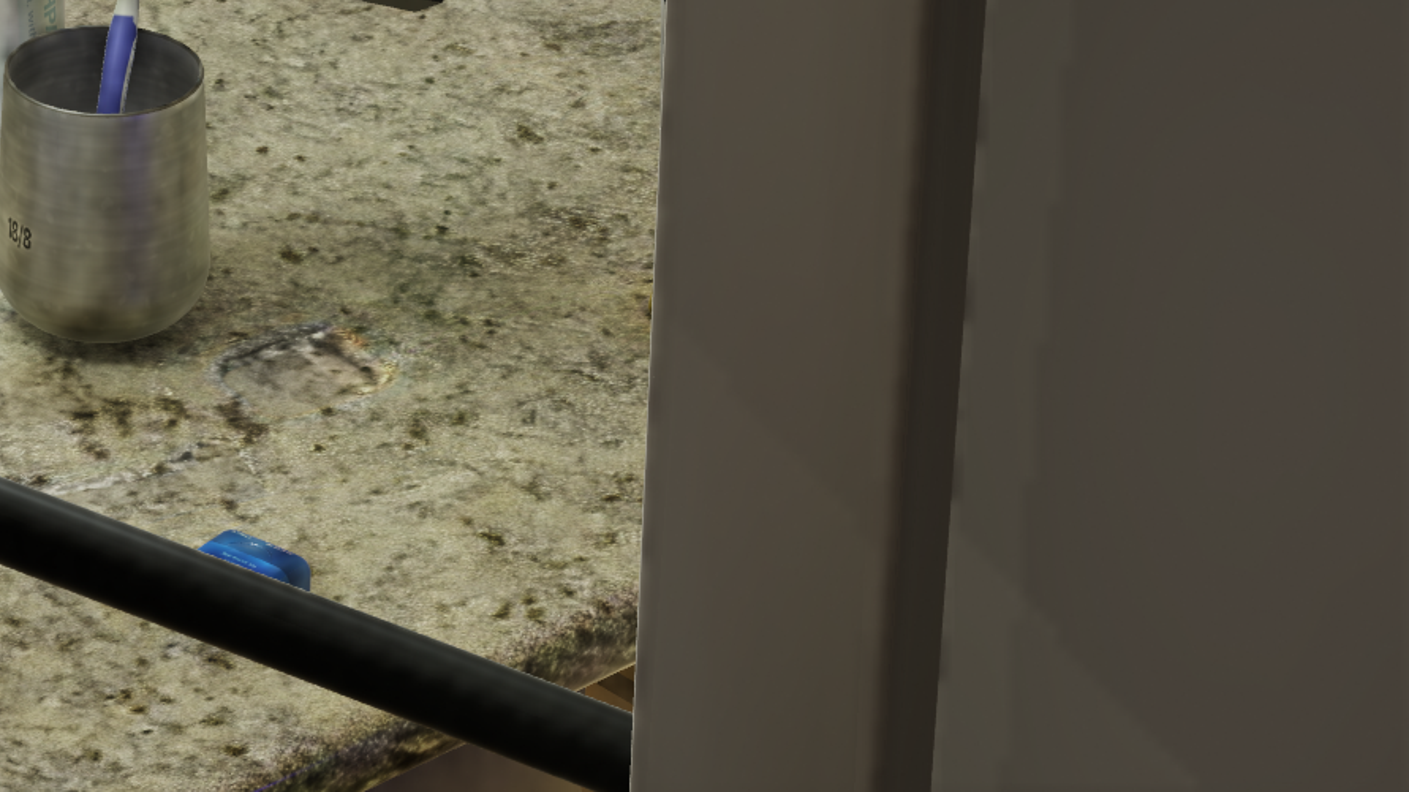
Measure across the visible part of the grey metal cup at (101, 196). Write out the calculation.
Actual span ≈ 12.8 cm
Edges: (101, 25), (101, 342)
Span in the image = 342 − 25 = 317 px
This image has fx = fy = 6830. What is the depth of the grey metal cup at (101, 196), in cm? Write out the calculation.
Distance = focal length × actual span / span in the image = 6830 × 12.8 / 317 = 275.8 cm
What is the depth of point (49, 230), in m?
2.68
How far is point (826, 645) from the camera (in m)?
0.99
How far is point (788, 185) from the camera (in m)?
0.96
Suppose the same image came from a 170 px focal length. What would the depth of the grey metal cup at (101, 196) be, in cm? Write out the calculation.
Distance = focal length × actual span / span in the image = 170 × 12.8 / 317 = 6.9 cm
